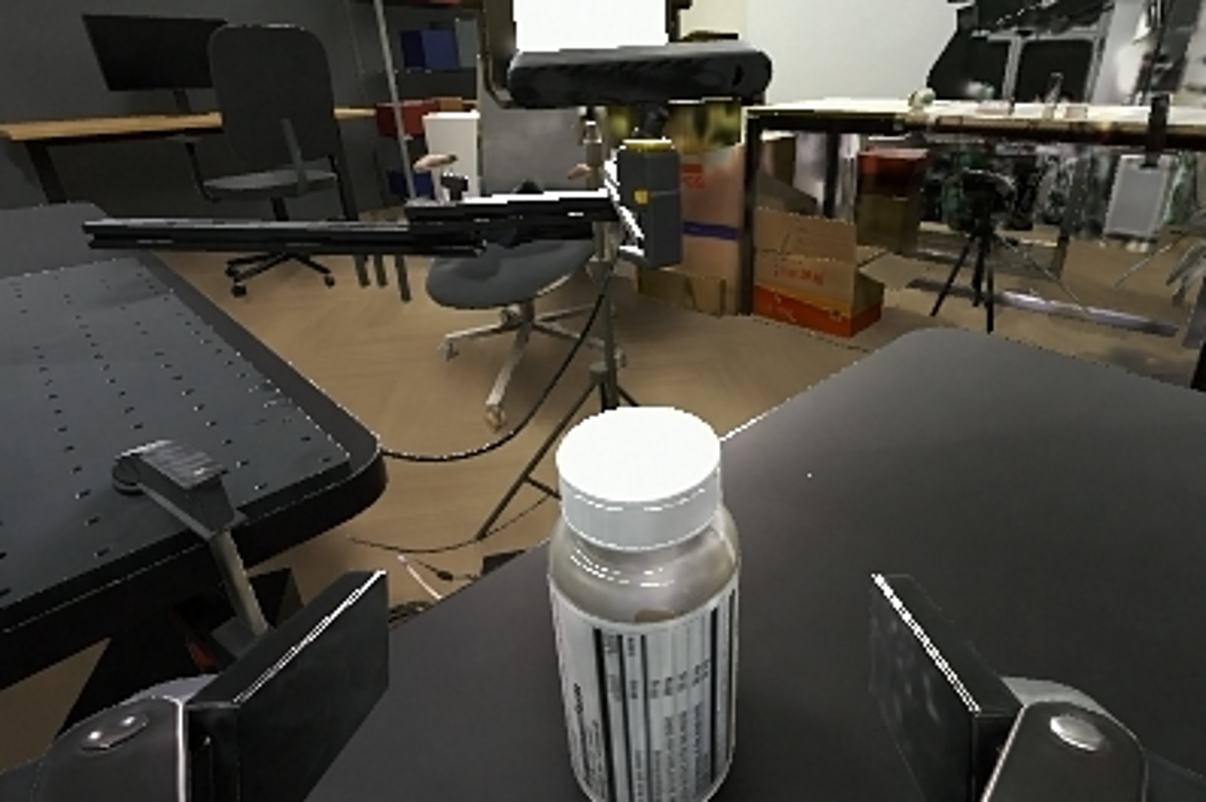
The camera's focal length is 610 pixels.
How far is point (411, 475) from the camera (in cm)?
152.4
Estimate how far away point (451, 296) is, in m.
1.499
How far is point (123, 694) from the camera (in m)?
0.695
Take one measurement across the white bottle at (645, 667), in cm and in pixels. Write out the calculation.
True size ≈ 4.6 cm
Endpoints: (562, 675), (737, 659)
Size in pixels = √((737 − 562)² + (675 − 659)²) = 176 px
